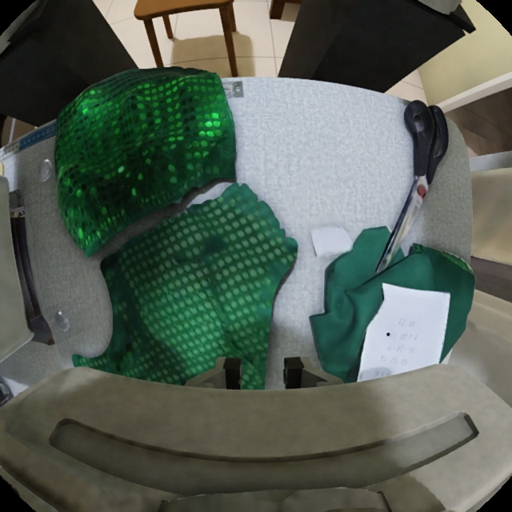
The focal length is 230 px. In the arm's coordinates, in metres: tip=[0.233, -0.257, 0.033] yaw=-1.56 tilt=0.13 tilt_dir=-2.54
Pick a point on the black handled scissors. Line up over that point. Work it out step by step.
Black handled scissors: at (422, 144)
Spot straight below the gripper: (254, 318)
Offset right in the picture ≈ 0.191 m
Offset up in the picture ≈ 0.183 m
Picture right, in the arm's axes = (cos(yaw), sin(yaw)) = (cos(-1.56), sin(-1.56)) = (0.011, -1.000)
Picture up, in the arm's axes = (-sin(yaw), cos(yaw)) = (1.000, 0.011)
Move = offset right × picture right + offset up × picture up = 0.191 × (0.011, -1.000) + 0.183 × (1.000, 0.011) = (0.185, -0.189) m
Goal = tip + move = (0.233, -0.257) + (0.185, -0.189) = (0.418, -0.446) m
Length of the move = √(0.185² + (-0.189)²) = 0.264 m
Lined up to begin with (within 0.02 m)? 0.264 ≥ 0.02, so no
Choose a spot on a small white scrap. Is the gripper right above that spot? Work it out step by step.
Small white scrap: at (338, 235)
Spot straight below the gripper: (254, 318)
Offset right in the picture ≈ 0.081 m
Offset up in the picture ≈ 0.075 m
Picture right, in the arm's axes = (cos(yaw), sin(yaw)) = (cos(-1.56), sin(-1.56)) = (0.011, -1.000)
Picture up, in the arm's axes = (-sin(yaw), cos(yaw)) = (1.000, 0.011)
Move = offset right × picture right + offset up × picture up = 0.081 × (0.011, -1.000) + 0.075 × (1.000, 0.011) = (0.076, -0.080) m
Goal = tip + move = (0.233, -0.257) + (0.076, -0.080) = (0.309, -0.337) m
Length of the move = √(0.076² + (-0.080)²) = 0.110 m
Lined up (within 0.02 m)? 0.110 ≥ 0.02, so no
